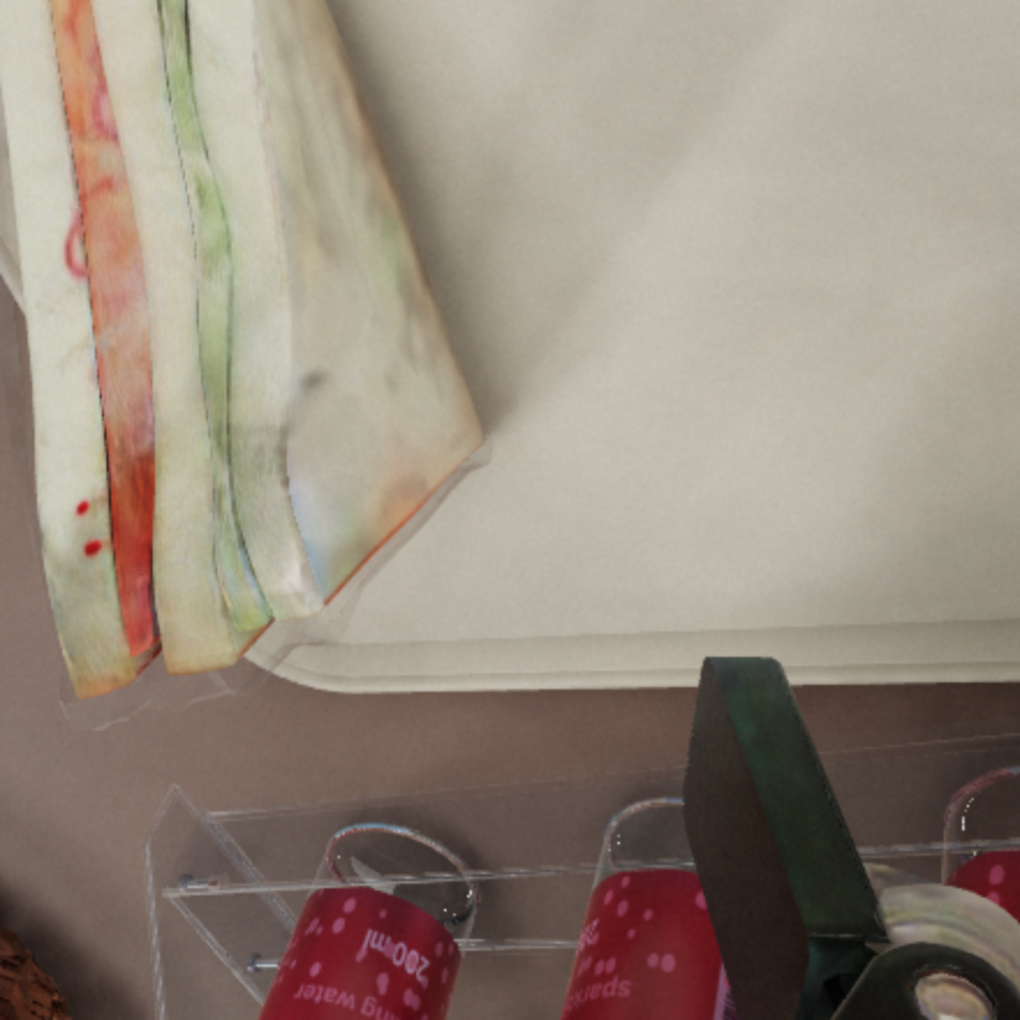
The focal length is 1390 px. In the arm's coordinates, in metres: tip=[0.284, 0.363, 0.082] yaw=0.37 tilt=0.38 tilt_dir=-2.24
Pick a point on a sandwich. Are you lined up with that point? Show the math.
Sandwich: at (248, 415)
Where the gripper would land: (555, 117)
Gap right in the picture ≈ -0.026 m
Gap up in the picture ≈ -0.011 m
Picture right, in the arm's axes = (cos(yaw), sin(yaw)) = (cos(0.37), sin(0.37)) = (0.932, 0.362)
Picture up, in the arm's axes = (-sin(yaw), cos(yaw)) = (-0.362, 0.932)
Move = gap right × picture right + gap up × picture up = -0.026 × (0.932, 0.362) + (-0.011) × (-0.362, 0.932) = (-0.020, -0.020) m
Goal = tip + move = (0.284, 0.363) + (-0.020, -0.020) = (0.264, 0.343) m
Length of the move = √((-0.020)² + (-0.020)²) = 0.028 m
Lined up (within 0.02 m)? 0.028 ≥ 0.02, so no
